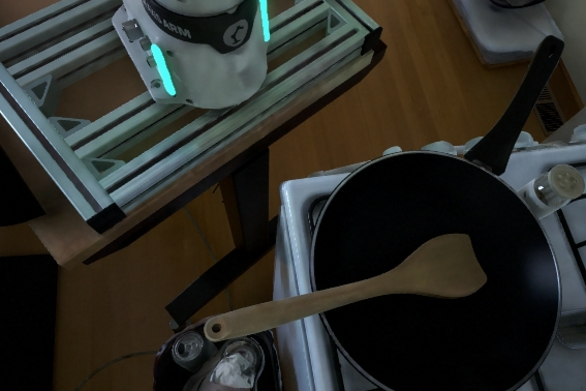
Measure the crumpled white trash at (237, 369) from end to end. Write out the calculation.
Physical size ≈ 5.9 cm
Edge pixels: (216, 366), (254, 373)
Apparent size = √((254 − 216)² + (373 − 366)²) = 39 px
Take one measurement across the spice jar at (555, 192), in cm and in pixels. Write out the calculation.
Physical size ≈ 4.2 cm
Edge pixels: (542, 173), (564, 206)
Apparent size = √((564 − 542)² + (206 − 173)²) = 40 px
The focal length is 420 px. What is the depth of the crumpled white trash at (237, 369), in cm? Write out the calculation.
Depth = focal length × physical size ÷ apparent size = 420 × 5.9 ÷ 39 = 63.5 cm
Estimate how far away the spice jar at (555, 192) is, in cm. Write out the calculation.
Depth = focal length × physical size ÷ apparent size = 420 × 4.2 ÷ 40 = 44.1 cm
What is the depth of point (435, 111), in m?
1.75
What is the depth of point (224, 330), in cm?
34.2
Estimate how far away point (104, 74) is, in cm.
59.9
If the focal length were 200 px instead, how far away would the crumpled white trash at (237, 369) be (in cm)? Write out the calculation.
Depth = focal length × physical size ÷ apparent size = 200 × 5.9 ÷ 39 = 30.3 cm
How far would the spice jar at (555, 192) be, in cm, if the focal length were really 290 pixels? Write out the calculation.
Depth = focal length × physical size ÷ apparent size = 290 × 4.2 ÷ 40 = 30.4 cm
